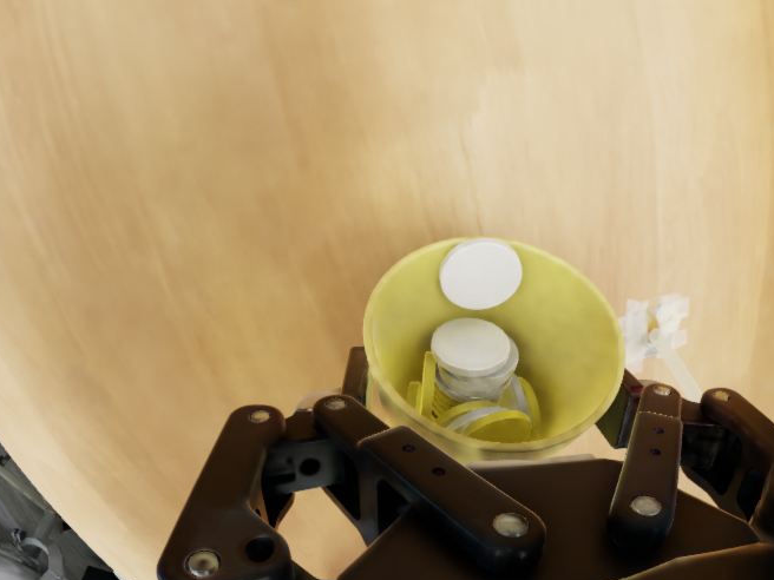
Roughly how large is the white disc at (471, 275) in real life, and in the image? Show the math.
Physical size ≈ 2.8 cm
Endpoints: (441, 286), (519, 260)
Size in the image = √((519 - 441)² + (286 - 260)²) = 82 px
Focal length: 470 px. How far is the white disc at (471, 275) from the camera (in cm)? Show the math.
Distance = focal length · physical size / size in the image = 470 · 2.8 / 82 = 16.0 cm
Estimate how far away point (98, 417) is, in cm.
24.4
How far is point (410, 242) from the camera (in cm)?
20.2
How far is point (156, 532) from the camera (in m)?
0.298
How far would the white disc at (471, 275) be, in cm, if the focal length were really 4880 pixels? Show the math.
Distance = focal length · physical size / size in the image = 4880 · 2.8 / 82 = 166.6 cm
